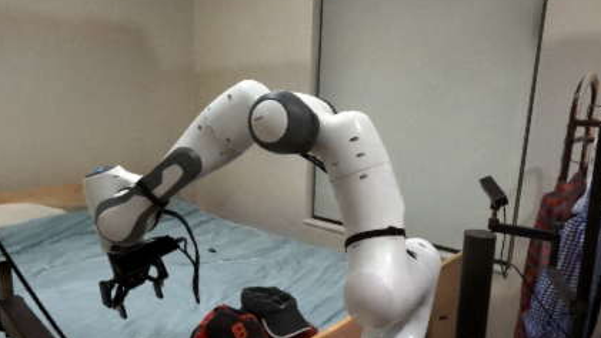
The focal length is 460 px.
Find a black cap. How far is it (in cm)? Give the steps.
Position in the image: (276, 308)
Opposite edges: (263, 324), (288, 294)
Size in the image = sqrt((288 - 263)^2 + (324 - 294)^2) = 39 px
Real size ≈ 11.9 cm
Distance = focal length * real size / size in the image = 460 * 11.9 / 39 = 140.4 cm
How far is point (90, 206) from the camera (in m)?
0.962
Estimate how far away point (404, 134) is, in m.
2.468
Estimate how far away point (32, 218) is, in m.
2.048
